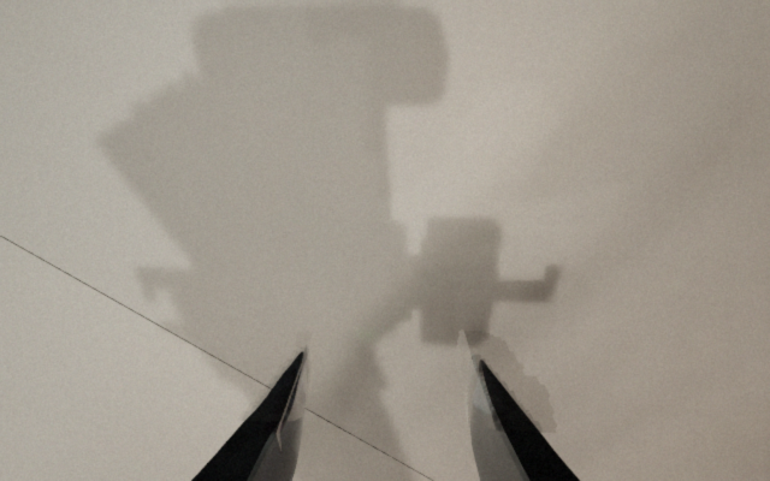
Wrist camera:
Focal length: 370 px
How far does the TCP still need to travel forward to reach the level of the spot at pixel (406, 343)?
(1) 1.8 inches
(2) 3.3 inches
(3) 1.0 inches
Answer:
1
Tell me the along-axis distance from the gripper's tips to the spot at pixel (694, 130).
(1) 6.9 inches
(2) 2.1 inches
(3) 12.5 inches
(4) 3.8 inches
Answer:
2
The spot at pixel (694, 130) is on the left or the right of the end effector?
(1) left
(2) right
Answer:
2
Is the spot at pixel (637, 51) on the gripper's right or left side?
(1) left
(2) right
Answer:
2
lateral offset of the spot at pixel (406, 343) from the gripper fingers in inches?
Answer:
0.4 inches to the right.
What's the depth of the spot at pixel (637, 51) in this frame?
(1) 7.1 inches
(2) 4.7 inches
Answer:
2
